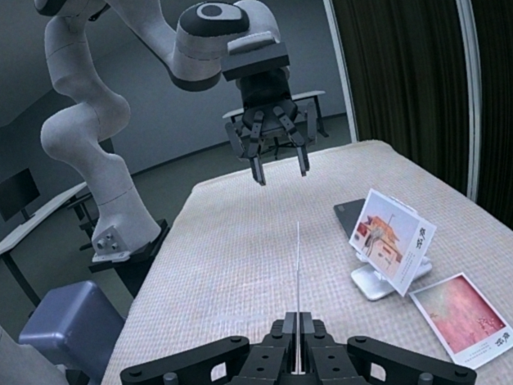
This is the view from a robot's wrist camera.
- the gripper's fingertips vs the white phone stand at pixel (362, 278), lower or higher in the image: lower
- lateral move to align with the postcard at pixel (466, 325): 200 millimeters to the right
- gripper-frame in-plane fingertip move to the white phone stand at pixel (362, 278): 90 millimeters to the right, 14 millimeters down
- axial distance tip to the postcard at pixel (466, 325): 117 millimeters
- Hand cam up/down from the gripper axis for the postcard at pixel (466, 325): down
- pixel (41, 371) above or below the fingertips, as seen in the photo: below
